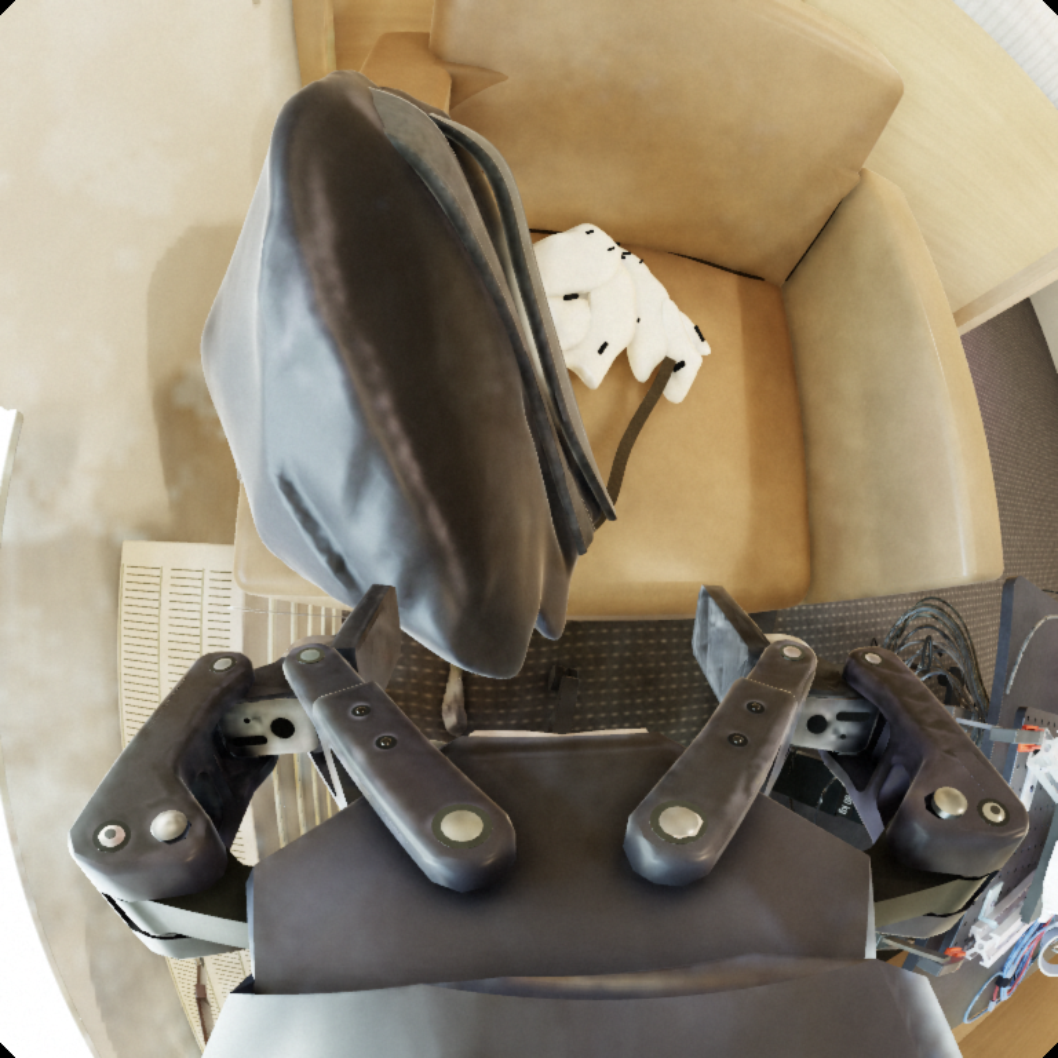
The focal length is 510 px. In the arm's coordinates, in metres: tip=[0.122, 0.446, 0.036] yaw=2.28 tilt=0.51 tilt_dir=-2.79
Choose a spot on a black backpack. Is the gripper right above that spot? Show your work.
Black backpack: pixel (349, 455)
Spot straight below the gripper: (498, 605)
Gap right in the picture ~ -0.070 m
Gap up in the picture ~ 0.058 m
Picture right, in the arm's axes = (cos(yaw), sin(yaw)) = (cos(2.28), sin(2.28)) = (-0.651, 0.759)
Picture up, in the arm's axes = (-sin(yaw), cos(yaw)) = (-0.759, -0.651)
Move = gap right * picture right + gap up * picture up = -0.070 * (-0.651, 0.759) + 0.058 * (-0.759, -0.651) = (0.002, -0.091) m
Goal = tip + move = (0.122, 0.446) + (0.002, -0.091) = (0.124, 0.355) m
Length of the move = sqrt(0.002**2 + (-0.091)**2) = 0.091 m
Lined up (within 0.02 m)? 0.091 >= 0.02, so no
